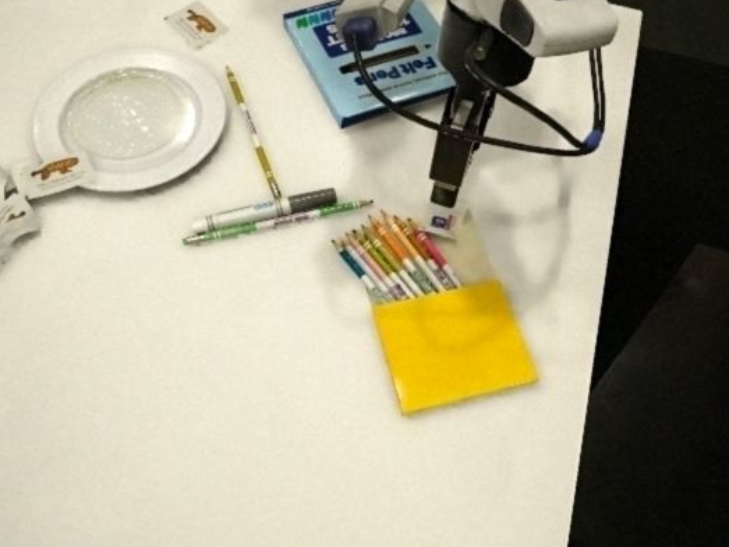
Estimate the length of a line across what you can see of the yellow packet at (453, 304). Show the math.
True size ≈ 12.0 cm
Edges: (376, 327), (503, 290)
Size in pixels = √((503 − 376)² + (327 − 290)²) = 132 px
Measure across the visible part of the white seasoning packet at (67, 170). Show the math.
True size ≈ 6.2 cm
Edges: (25, 183), (90, 163)
Size in pixels = √((90 − 25)² + (183 − 163)²) = 68 px
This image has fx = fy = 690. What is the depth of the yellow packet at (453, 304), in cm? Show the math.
Distance = focal length × true size ÷ size in pixels = 690 × 12.0 ÷ 132 = 62.7 cm
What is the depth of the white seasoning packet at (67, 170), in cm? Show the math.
Distance = focal length × true size ÷ size in pixels = 690 × 6.2 ÷ 68 = 62.9 cm
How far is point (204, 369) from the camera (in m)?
0.580
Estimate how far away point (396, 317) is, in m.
0.601
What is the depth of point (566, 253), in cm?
65.8
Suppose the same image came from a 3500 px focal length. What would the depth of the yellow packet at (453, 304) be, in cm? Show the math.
Distance = focal length × true size ÷ size in pixels = 3500 × 12.0 ÷ 132 = 318.2 cm
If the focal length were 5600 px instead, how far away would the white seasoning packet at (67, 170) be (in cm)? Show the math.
Distance = focal length × true size ÷ size in pixels = 5600 × 6.2 ÷ 68 = 510.6 cm
